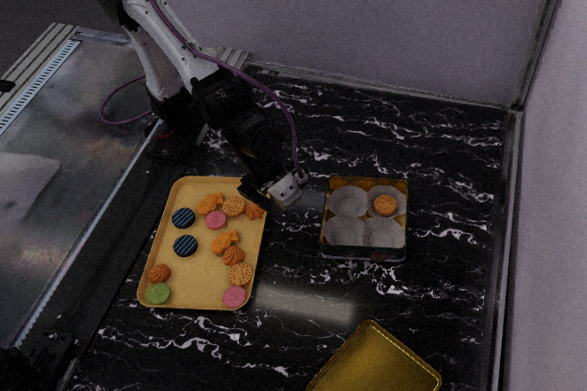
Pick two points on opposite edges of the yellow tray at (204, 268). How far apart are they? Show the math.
Real size ~ 22.3 cm
Opposite edges: (156, 234), (258, 255)
Size in the image = sqrt((258 - 156)**2 + (255 - 234)**2) = 104 px
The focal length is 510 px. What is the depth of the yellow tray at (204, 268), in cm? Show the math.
Depth = focal length * real size / size in the image = 510 * 22.3 / 104 = 109.4 cm
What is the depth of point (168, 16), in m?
0.819
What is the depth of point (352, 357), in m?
0.912
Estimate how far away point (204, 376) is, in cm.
89.9
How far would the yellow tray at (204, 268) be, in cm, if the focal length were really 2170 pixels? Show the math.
Depth = focal length * real size / size in the image = 2170 * 22.3 / 104 = 465.3 cm
